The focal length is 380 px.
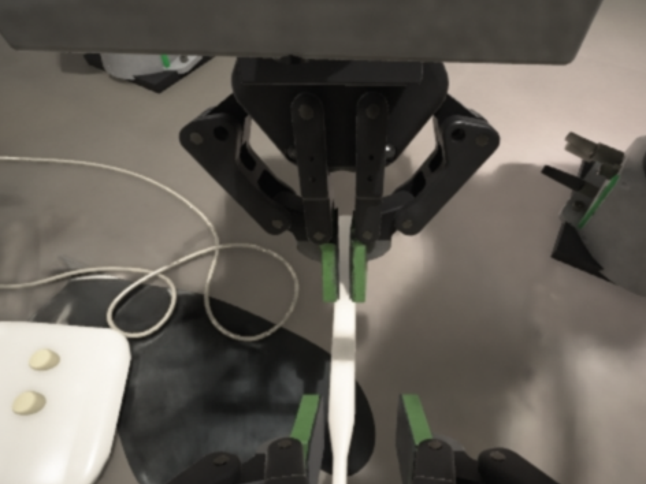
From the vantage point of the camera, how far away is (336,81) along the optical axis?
10.3 cm

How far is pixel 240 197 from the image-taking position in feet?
0.55

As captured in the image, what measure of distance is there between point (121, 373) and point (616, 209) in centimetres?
50.7

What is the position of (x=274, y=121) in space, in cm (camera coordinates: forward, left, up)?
(15.1, 1.8, 4.8)

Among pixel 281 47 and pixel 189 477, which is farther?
pixel 189 477

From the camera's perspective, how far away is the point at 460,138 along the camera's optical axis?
0.483ft

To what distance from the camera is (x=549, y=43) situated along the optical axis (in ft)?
0.15

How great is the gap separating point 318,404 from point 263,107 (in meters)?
0.12

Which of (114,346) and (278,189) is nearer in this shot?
(278,189)

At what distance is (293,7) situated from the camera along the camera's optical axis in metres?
0.05

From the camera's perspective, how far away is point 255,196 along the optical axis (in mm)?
166

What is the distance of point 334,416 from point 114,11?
0.16 m

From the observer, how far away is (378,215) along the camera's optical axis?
0.17 m

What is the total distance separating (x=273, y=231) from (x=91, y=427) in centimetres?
27.9

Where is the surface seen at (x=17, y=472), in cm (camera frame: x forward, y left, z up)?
(30.5, 22.5, -17.2)

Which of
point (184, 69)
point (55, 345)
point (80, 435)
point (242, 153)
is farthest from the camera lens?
point (184, 69)

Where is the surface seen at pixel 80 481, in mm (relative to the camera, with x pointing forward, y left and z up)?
(312, 186, -187)

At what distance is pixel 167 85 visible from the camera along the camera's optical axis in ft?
2.12

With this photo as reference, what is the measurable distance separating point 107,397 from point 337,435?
0.27m

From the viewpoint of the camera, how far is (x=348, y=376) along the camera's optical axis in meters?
0.18

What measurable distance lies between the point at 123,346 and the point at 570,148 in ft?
1.75

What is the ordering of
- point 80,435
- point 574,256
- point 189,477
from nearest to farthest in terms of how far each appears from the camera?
point 189,477 < point 80,435 < point 574,256
